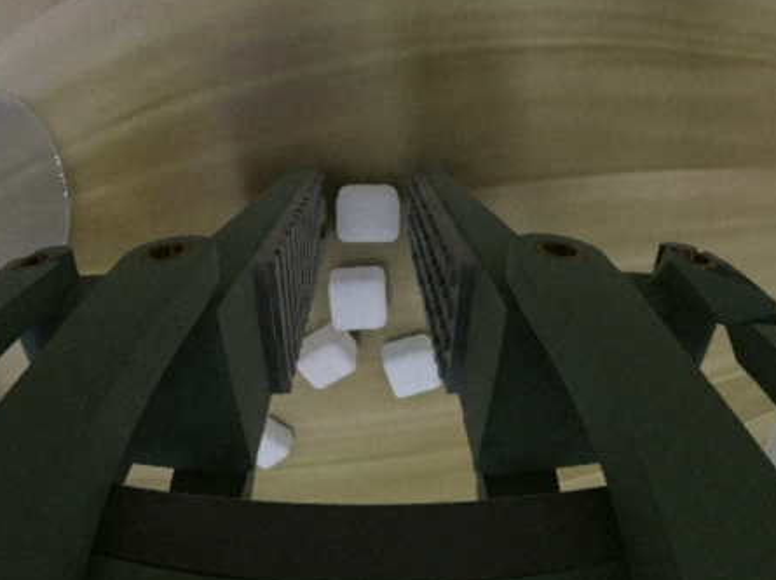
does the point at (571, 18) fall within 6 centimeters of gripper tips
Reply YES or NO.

NO.

